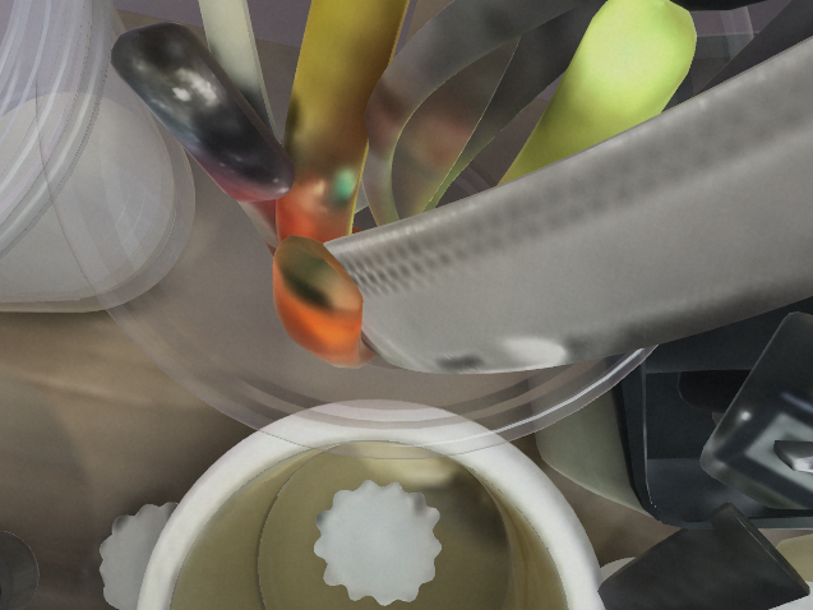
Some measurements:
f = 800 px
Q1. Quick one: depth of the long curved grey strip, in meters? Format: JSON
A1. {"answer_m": 0.085}

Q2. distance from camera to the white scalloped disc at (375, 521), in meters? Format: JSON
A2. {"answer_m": 0.197}

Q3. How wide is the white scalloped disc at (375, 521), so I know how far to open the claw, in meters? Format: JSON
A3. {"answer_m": 0.030}

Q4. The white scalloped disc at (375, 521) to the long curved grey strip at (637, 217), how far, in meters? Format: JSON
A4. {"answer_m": 0.128}

